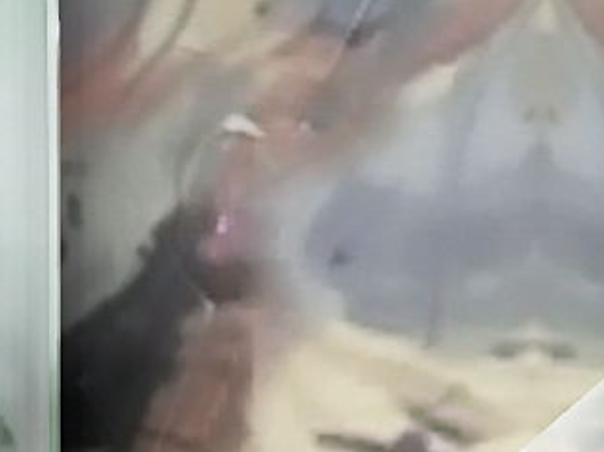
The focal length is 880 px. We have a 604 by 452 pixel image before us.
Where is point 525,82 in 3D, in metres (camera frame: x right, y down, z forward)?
(0.051, -0.033, 0.200)

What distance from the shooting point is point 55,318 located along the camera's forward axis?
17.8cm

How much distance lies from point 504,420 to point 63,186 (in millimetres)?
111

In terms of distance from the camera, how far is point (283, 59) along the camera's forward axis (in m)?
0.196

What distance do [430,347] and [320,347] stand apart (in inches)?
0.97

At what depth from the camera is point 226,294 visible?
19.4 centimetres

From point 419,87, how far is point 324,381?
0.227 ft

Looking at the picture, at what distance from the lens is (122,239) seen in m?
0.193

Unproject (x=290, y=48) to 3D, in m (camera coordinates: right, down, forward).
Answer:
(-0.003, -0.040, 0.196)

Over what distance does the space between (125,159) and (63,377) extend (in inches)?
1.94

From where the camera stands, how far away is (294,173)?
19.6 centimetres

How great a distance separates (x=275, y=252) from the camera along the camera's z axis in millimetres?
195

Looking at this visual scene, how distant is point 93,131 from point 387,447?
0.313 ft

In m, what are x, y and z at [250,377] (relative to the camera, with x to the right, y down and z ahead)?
(-0.011, 0.033, 0.194)

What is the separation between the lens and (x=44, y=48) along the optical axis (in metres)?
0.187

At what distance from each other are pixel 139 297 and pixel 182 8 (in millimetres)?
65

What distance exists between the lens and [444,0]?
0.199 m

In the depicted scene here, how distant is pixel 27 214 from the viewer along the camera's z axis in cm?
18.7
